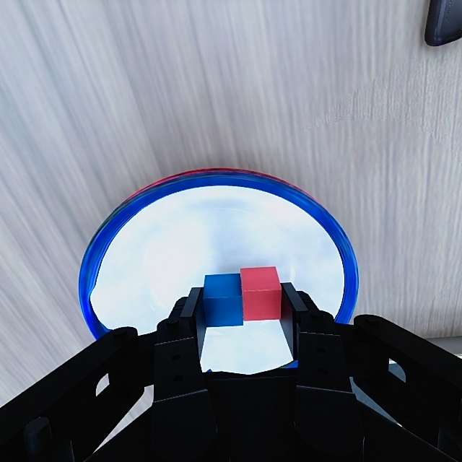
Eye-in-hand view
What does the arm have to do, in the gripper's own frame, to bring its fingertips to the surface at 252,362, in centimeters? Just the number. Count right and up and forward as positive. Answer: (0.8, -5.1, 2.7)
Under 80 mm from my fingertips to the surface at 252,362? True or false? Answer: true
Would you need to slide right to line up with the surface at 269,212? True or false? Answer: true
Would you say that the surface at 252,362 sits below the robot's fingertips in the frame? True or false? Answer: true
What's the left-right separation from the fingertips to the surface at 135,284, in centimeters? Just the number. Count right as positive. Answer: -6.3
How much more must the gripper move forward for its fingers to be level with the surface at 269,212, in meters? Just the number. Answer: 0.012
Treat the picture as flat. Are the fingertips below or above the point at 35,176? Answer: below
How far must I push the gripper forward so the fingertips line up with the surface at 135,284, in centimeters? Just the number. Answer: 2.0
